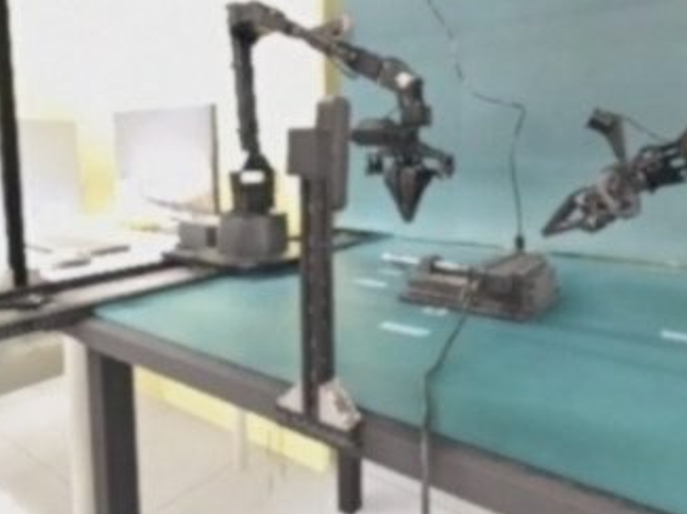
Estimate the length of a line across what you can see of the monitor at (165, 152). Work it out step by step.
Real size ≈ 32.1 cm
Edge pixels: (164, 107), (168, 216)
Size in pixels = sqrt((168 - 164)^2 + (216 - 107)^2) = 109 px
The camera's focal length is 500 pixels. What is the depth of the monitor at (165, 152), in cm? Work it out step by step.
Distance from the camera = focal length * real size / size in pixels = 500 * 32.1 / 109 = 147.2 cm
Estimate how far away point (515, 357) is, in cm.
52.0
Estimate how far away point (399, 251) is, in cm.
107.7
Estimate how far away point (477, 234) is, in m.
1.126
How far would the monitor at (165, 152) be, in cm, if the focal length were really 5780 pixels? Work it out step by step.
Distance from the camera = focal length * real size / size in pixels = 5780 * 32.1 / 109 = 1702.2 cm
